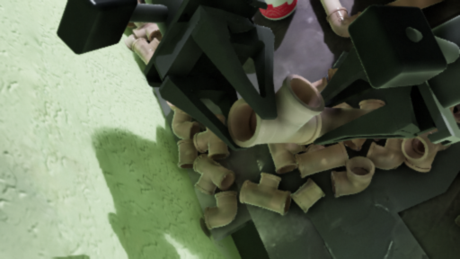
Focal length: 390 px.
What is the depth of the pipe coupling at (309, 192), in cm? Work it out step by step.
Physical size ≈ 3.8 cm
Endpoints: (297, 204), (317, 186)
Size in pixels = √((317 − 297)² + (204 − 186)²) = 27 px
Distance = focal length × physical size ÷ size in pixels = 390 × 3.8 ÷ 27 = 54.9 cm
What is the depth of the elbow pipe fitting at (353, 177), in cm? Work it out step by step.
Physical size ≈ 4.9 cm
Endpoints: (350, 159), (356, 193)
Size in pixels = √((356 − 350)² + (193 − 159)²) = 35 px
Distance = focal length × physical size ÷ size in pixels = 390 × 4.9 ÷ 35 = 54.6 cm
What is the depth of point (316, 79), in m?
0.641
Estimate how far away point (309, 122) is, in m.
0.300
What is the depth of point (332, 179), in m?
0.566
